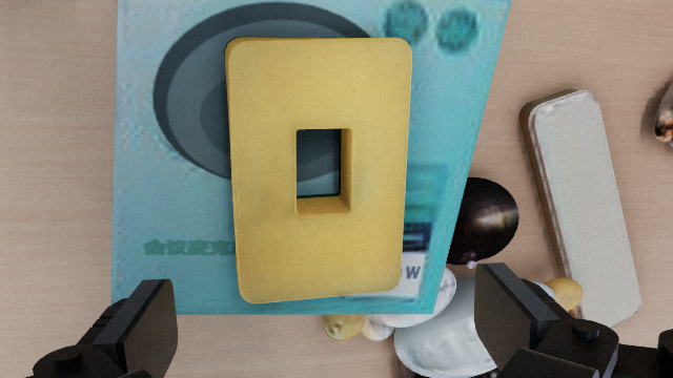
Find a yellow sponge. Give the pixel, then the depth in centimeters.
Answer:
(288, 96), 18.0 centimeters

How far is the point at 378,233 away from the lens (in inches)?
8.09

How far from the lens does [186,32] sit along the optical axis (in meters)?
0.189

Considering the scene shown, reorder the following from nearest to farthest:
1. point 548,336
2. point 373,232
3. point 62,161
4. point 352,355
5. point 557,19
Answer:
1. point 548,336
2. point 373,232
3. point 62,161
4. point 557,19
5. point 352,355

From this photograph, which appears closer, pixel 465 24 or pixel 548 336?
pixel 548 336

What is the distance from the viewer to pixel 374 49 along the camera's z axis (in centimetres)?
18.1

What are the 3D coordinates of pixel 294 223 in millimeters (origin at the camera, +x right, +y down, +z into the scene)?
(-16, 13, 196)

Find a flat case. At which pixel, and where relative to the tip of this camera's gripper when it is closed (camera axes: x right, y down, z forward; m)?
(572, 221), offset (0.159, -0.010, 0.189)

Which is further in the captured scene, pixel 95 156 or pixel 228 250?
pixel 95 156

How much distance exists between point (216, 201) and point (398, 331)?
0.584 ft

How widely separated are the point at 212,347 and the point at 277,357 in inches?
1.74

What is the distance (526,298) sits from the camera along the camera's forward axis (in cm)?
12.0

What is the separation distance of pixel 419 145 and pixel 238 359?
20.8cm

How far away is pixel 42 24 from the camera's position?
0.258 metres

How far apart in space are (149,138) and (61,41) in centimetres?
10.8

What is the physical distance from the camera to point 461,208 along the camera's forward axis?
0.958ft

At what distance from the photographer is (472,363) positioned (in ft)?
1.006

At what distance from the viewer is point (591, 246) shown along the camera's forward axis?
352 mm

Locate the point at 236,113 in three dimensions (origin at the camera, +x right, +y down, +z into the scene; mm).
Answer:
(-35, -26, 178)
